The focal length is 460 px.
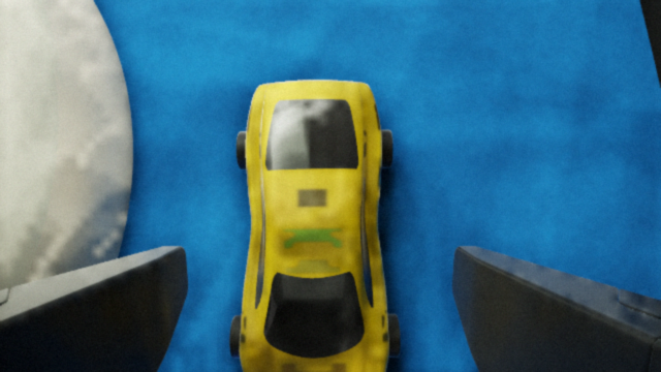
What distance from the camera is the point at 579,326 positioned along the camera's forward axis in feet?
0.174

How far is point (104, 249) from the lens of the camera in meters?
0.110

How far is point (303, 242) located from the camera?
0.314 ft

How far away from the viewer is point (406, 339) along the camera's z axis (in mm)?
110

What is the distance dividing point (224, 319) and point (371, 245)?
41 millimetres

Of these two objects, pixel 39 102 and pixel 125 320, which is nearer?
pixel 125 320

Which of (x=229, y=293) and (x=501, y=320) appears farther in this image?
(x=229, y=293)

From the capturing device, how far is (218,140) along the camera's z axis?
0.121m

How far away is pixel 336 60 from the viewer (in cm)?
12.5

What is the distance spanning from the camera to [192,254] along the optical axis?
0.114 meters

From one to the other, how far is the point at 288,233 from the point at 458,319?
1.90 inches

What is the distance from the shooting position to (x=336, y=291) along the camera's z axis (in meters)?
0.095

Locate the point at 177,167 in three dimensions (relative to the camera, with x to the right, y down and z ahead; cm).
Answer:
(-4.0, -0.5, 11.9)

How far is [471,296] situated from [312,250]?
0.033 meters

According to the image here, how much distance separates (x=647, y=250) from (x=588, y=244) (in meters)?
0.015

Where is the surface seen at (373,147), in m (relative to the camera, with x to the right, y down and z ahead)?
(0.010, -0.009, 0.105)

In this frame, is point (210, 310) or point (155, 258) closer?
point (155, 258)

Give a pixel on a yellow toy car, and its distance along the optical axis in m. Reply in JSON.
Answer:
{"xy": [327, 131], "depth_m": 0.101}
